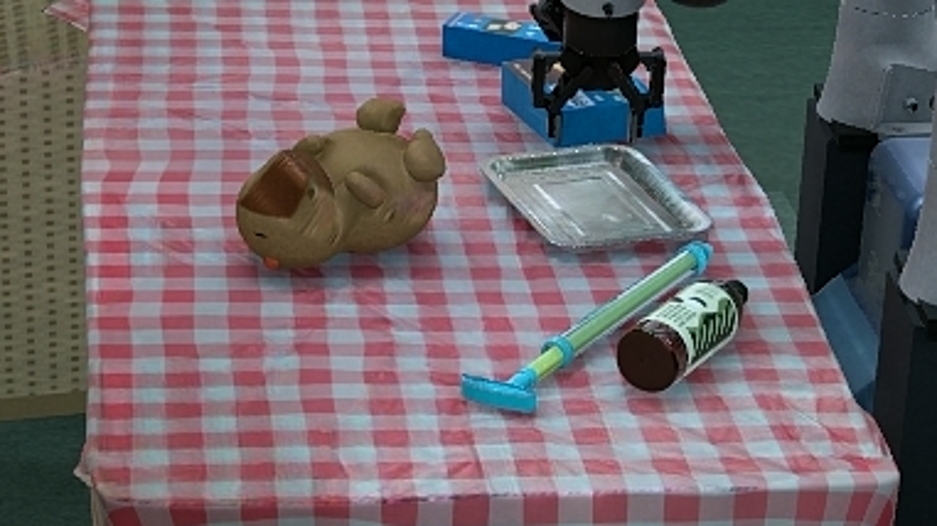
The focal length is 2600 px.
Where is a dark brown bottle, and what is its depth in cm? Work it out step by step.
Position in the image: (692, 323)
Edge pixels: (659, 307), (701, 361)
Apparent size = sqrt((701 - 659)**2 + (361 - 307)**2) = 68 px
Real size ~ 6.4 cm
Distance from the camera = focal length * real size / apparent size = 2600 * 6.4 / 68 = 244.7 cm
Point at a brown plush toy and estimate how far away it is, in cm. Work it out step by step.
Position in the image: (281, 202)
Edge pixels: (251, 250), (436, 142)
Apparent size = sqrt((436 - 251)**2 + (250 - 142)**2) = 214 px
Real size ~ 21.4 cm
Distance from the camera = focal length * real size / apparent size = 2600 * 21.4 / 214 = 260.0 cm
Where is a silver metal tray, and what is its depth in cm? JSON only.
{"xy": [552, 195], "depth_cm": 282.4}
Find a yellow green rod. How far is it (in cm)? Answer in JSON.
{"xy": [520, 396], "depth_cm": 236.0}
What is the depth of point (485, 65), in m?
3.19
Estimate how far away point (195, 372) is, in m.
2.41
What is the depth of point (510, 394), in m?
2.36
